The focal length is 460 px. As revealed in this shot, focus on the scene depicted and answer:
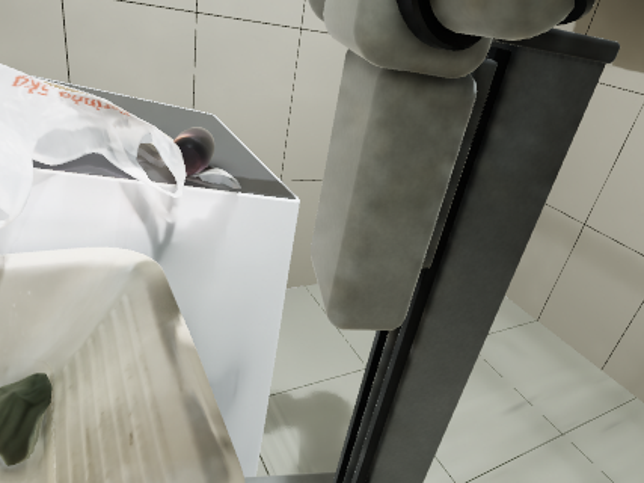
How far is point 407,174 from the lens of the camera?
1.363ft

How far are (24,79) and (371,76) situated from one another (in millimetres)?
495

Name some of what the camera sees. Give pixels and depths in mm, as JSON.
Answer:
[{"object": "dark green cloth", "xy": [9, 408], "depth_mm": 604}, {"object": "white plastic bag", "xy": [59, 129], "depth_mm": 621}]

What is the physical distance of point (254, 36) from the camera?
1.508 meters

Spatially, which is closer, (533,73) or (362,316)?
(533,73)

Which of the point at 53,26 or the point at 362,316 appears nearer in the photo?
the point at 362,316

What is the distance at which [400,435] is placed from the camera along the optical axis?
662mm

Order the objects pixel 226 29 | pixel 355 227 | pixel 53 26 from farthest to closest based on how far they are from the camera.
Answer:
pixel 226 29 > pixel 53 26 > pixel 355 227

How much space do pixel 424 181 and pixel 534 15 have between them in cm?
17.5

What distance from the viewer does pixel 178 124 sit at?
1.081 m

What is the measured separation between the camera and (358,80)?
442 millimetres

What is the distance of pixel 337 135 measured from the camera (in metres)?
0.511

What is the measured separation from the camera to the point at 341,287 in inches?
18.74

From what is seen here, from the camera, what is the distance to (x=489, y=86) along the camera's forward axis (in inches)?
16.25

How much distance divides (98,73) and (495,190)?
1291 mm

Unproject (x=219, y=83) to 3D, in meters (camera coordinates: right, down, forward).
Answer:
(-0.340, -0.524, 1.532)

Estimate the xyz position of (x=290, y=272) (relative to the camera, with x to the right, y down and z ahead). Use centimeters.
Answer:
(-14.3, 14.1, 209.3)

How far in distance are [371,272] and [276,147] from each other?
135.7 centimetres
